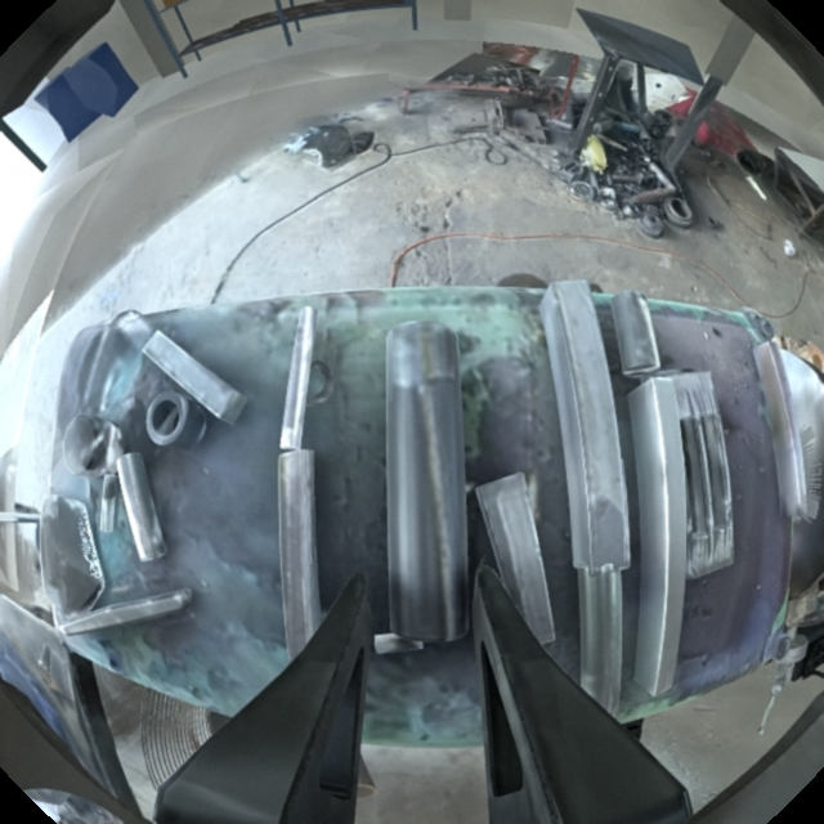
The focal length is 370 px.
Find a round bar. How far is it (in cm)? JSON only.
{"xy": [440, 500], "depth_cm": 9.5}
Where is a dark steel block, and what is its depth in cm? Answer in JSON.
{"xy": [72, 558], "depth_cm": 11.0}
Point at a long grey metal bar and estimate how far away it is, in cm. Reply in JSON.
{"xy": [587, 461], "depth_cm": 9.8}
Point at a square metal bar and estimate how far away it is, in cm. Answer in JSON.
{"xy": [666, 502], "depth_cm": 9.2}
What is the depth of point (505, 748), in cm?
6.2
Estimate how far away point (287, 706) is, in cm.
4.5
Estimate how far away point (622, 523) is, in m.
0.09
